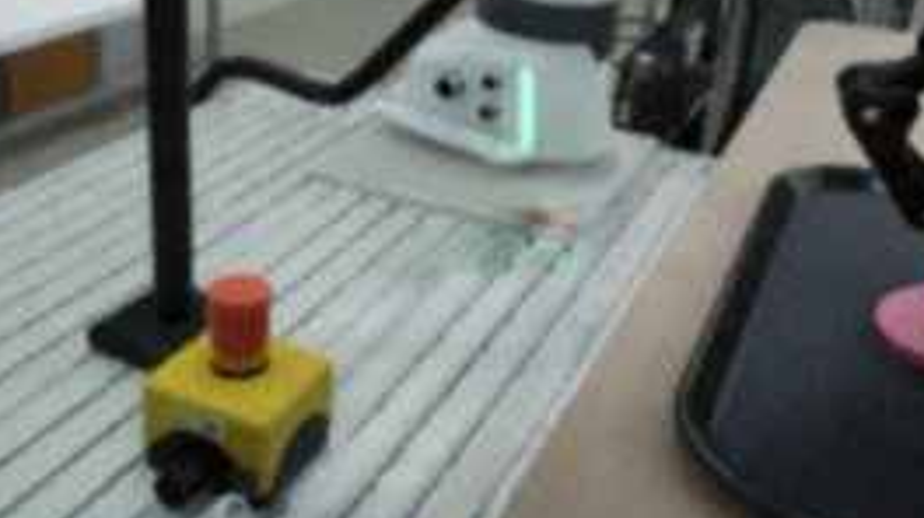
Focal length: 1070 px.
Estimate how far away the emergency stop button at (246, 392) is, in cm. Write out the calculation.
Real size ≈ 9.9 cm
Edges: (140, 392), (331, 392)
Size in pixels = 331 - 140 = 191 px
Depth = focal length · real size / size in pixels = 1070 · 9.9 / 191 = 55.5 cm
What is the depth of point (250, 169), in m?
0.956
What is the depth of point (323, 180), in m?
0.930
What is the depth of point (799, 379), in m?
0.442
